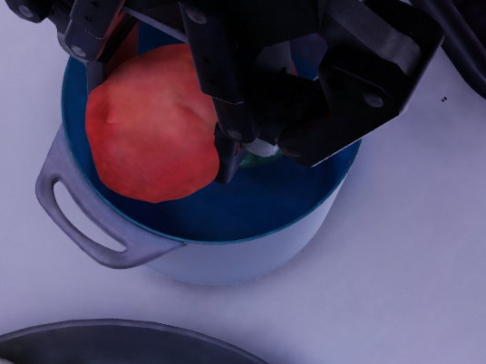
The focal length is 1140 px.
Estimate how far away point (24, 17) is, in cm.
34.3
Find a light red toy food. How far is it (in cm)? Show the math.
Position in the image: (151, 153)
Endpoints: (132, 58), (172, 200)
Size in the image = √((172 - 132)² + (200 - 58)²) = 148 px
Actual size ≈ 4.8 cm
Depth = focal length × actual size / size in the image = 1140 × 4.8 / 148 = 37.0 cm
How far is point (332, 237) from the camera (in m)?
0.486
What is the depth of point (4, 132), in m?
0.506
